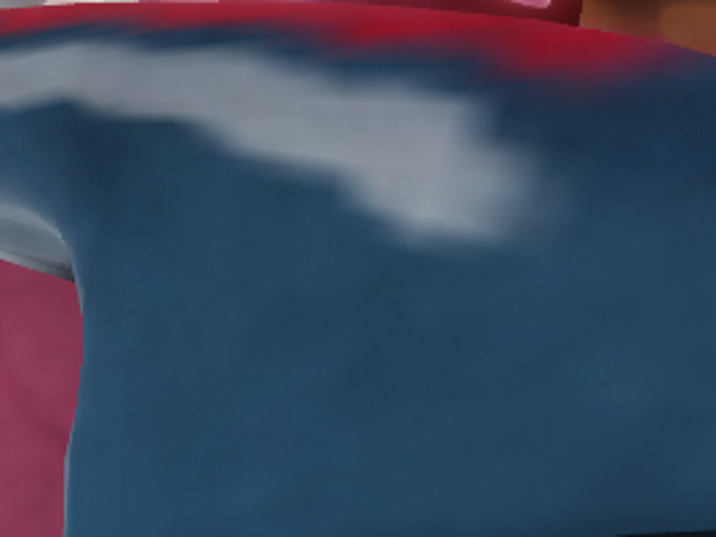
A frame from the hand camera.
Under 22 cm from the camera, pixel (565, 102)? yep
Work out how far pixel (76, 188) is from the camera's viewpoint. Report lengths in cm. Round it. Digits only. 12
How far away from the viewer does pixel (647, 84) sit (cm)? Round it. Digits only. 10
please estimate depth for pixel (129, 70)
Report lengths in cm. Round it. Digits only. 12
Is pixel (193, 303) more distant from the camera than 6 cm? yep
